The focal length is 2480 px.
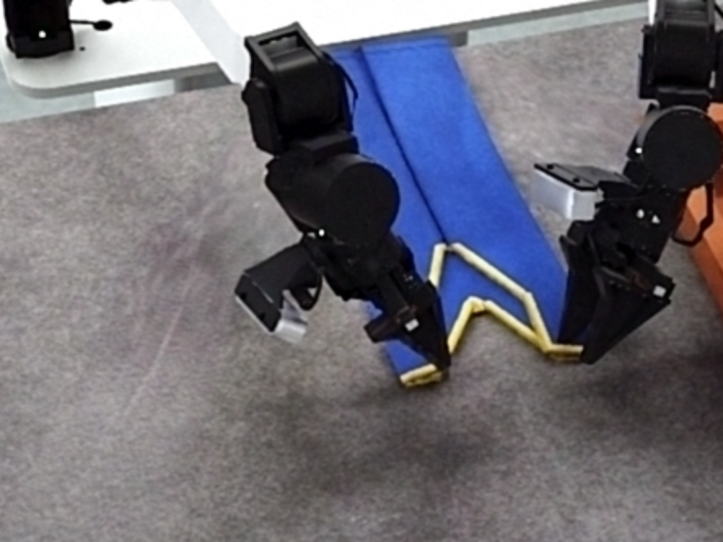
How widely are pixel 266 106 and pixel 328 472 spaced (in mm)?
284

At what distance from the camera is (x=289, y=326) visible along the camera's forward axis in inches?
70.99

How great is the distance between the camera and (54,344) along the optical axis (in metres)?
1.96

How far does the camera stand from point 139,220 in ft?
6.83

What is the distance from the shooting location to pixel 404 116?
218.3 centimetres

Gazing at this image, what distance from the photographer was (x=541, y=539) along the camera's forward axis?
1794mm

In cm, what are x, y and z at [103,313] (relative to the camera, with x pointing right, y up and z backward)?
(-20.7, -3.4, -198.6)

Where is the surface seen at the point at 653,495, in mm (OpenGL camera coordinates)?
(216, -166, -1830)

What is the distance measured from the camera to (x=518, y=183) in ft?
6.97

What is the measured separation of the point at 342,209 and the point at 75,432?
30.1cm

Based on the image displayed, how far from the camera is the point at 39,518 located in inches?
71.10

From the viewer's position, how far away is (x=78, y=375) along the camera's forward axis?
6.326ft

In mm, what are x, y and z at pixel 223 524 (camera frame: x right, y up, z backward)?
(-100, -185, -1802)

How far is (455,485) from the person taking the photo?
6.024 feet
